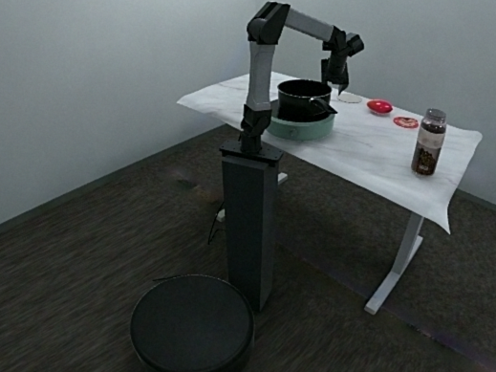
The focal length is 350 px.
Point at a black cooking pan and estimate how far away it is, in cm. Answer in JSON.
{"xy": [299, 91], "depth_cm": 131.8}
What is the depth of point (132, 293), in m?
1.467
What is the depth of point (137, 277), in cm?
155.1
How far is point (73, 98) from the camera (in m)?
1.903
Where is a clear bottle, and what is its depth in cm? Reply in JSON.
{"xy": [422, 165], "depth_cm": 93.3}
